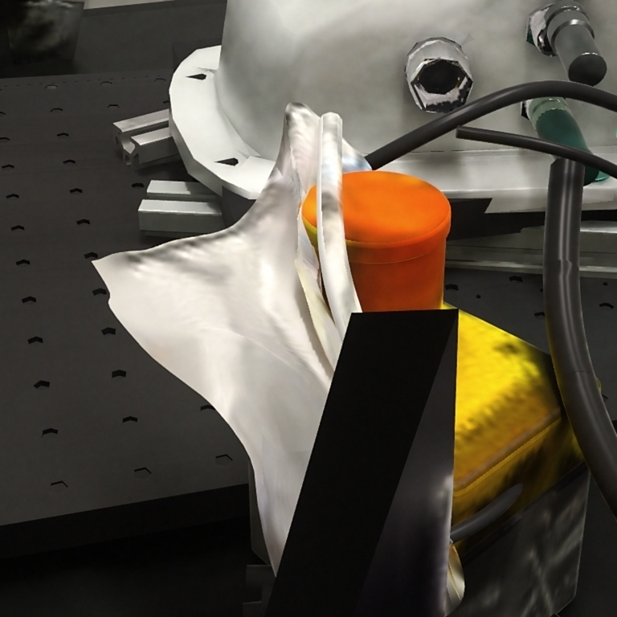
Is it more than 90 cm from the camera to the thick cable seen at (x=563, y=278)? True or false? False
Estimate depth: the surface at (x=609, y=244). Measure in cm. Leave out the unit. 54.3
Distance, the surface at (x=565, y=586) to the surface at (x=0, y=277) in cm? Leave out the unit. 23.9
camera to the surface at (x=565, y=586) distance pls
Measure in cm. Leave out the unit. 42.1
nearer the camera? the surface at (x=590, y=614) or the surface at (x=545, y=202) surface at (x=590, y=614)
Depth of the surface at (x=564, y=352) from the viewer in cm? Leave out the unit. 38.2
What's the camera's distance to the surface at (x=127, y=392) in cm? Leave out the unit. 48.2
